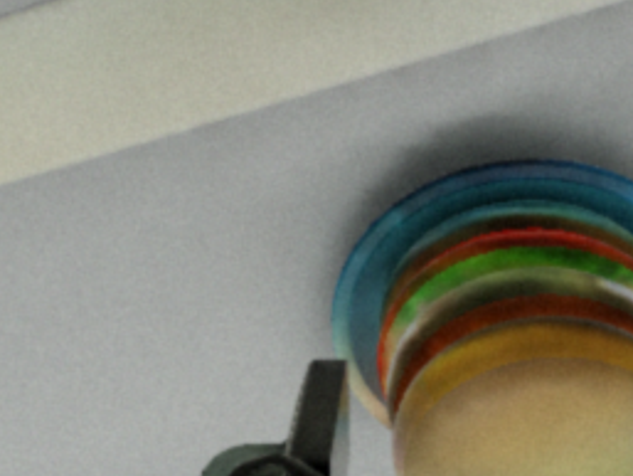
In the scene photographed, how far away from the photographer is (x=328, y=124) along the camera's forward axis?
0.215 metres

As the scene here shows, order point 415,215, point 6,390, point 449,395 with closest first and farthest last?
point 449,395 → point 415,215 → point 6,390

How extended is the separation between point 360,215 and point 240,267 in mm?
37

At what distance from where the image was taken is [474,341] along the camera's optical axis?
0.169 m

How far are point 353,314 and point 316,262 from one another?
20 mm

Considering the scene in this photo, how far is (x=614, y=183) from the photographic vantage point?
0.196m

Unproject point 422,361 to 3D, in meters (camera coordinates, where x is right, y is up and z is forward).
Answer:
(0.023, -0.027, 0.185)

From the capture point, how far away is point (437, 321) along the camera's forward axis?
0.600 feet

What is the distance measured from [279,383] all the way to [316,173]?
0.068 meters

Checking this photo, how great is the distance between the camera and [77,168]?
228 mm

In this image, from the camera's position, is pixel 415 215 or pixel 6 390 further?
pixel 6 390

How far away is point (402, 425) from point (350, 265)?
0.168ft

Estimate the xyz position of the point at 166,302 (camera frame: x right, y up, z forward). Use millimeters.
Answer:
(-41, -18, 245)

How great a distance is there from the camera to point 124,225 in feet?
0.770

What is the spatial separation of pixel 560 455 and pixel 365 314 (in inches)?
2.82

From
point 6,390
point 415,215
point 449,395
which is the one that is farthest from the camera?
point 6,390

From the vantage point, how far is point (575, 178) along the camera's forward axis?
0.644 ft

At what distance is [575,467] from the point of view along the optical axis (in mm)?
170

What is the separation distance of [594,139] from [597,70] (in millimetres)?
17

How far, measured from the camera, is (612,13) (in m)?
0.194

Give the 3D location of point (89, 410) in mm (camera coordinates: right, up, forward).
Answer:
(-67, -52, 266)
